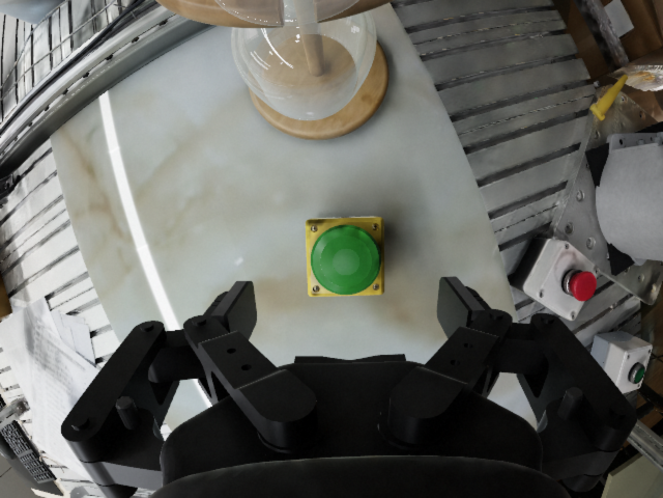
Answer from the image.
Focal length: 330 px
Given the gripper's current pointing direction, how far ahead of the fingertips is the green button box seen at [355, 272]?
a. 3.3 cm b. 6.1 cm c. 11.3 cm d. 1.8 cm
c

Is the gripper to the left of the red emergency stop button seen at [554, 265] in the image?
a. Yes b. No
a

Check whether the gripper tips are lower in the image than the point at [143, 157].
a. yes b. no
a

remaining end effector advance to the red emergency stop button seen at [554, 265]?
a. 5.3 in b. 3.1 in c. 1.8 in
a

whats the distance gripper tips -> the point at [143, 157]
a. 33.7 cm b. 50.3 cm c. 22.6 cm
a

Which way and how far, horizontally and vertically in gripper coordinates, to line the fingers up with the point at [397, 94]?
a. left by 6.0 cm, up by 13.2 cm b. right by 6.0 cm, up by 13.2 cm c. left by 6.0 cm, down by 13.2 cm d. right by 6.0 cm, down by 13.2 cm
b

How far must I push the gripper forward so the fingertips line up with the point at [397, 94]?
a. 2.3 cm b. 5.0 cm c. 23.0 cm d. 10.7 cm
c

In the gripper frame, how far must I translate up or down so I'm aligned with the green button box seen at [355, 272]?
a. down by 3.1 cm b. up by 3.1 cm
a

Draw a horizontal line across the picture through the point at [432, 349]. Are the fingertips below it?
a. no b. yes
a

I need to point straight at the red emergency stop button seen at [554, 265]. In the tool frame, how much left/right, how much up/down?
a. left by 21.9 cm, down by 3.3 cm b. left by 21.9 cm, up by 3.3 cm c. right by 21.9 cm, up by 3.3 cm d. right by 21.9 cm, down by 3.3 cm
d

